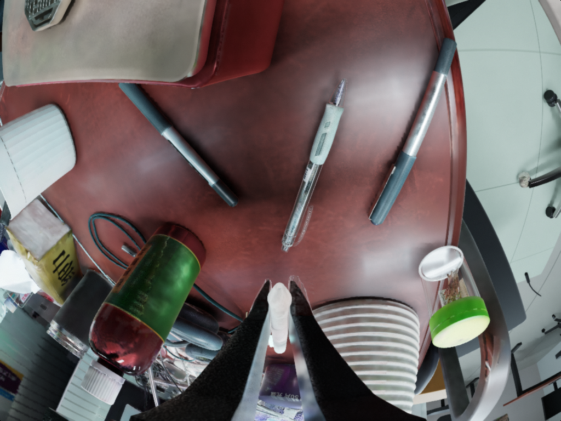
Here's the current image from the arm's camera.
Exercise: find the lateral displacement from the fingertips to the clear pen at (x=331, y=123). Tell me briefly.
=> Roughly 3.0 centimetres right for the clear pen at (x=331, y=123).
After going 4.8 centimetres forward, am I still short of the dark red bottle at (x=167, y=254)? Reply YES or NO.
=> YES
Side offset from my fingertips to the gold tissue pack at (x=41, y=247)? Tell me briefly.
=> 34.9 centimetres left or so.
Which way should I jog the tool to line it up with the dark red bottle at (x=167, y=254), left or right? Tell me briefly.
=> left
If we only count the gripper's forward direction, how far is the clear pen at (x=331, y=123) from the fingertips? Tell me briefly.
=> 7.0 centimetres or so.
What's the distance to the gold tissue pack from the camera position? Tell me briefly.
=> The gold tissue pack sits about 22.7 centimetres away.
